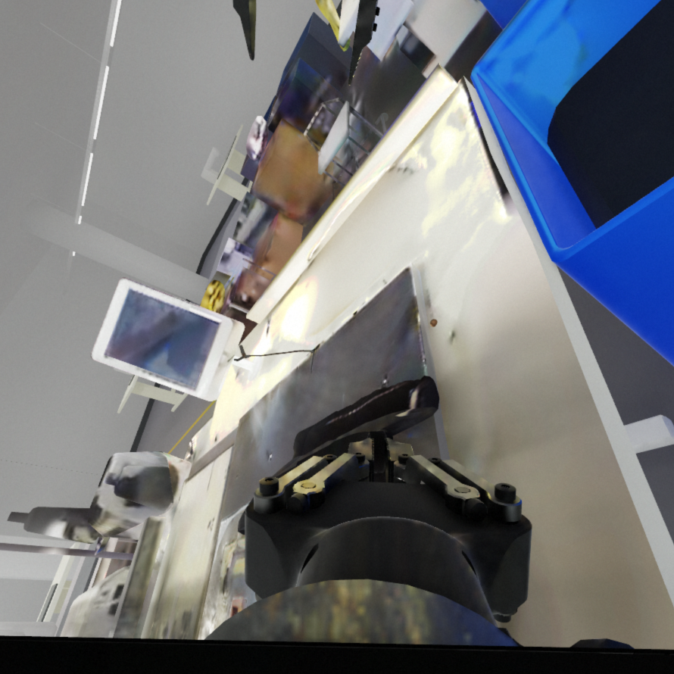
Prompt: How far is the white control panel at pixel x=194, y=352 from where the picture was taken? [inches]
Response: 26.2

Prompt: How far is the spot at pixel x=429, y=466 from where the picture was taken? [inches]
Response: 5.6

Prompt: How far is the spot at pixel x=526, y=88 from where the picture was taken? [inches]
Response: 22.1

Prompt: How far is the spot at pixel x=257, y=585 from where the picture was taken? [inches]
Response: 4.5

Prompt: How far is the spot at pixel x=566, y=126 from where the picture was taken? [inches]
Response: 20.0

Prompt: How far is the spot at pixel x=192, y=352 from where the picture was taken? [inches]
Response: 26.2

